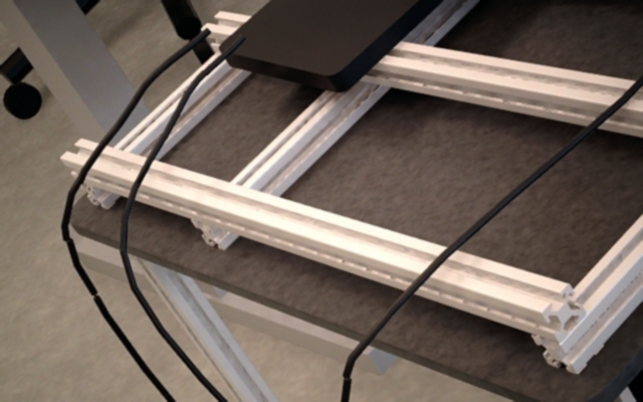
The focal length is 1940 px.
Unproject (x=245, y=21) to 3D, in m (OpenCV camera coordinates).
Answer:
(-0.049, -0.116, 1.257)

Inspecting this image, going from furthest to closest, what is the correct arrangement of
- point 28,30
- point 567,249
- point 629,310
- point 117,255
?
point 117,255 > point 28,30 > point 567,249 > point 629,310

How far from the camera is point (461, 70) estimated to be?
3.512ft

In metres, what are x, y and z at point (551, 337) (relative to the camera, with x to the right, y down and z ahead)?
(0.104, 0.062, 0.881)

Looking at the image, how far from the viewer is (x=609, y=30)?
3.631ft

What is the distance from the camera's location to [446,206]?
1050 millimetres

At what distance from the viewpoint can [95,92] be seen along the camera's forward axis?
2.169 meters

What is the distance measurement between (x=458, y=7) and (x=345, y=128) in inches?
4.34

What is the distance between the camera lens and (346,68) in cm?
111.3

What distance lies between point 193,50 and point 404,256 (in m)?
1.912

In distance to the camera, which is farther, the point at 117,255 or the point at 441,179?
the point at 117,255

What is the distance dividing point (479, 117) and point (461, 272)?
19.0 centimetres

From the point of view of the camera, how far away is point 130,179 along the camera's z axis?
3.828 ft

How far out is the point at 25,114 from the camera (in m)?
3.069

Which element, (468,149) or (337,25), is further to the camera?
(337,25)

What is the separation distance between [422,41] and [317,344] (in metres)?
1.013

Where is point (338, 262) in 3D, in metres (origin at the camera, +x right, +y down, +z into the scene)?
(0.009, 0.032, 1.010)

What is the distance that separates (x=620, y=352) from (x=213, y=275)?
303 millimetres

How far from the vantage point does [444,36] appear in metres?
1.197

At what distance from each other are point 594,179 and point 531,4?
20.4 centimetres

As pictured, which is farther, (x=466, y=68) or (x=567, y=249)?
(x=466, y=68)

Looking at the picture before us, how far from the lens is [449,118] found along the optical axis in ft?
3.673

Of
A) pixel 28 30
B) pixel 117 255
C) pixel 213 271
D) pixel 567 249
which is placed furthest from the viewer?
pixel 117 255
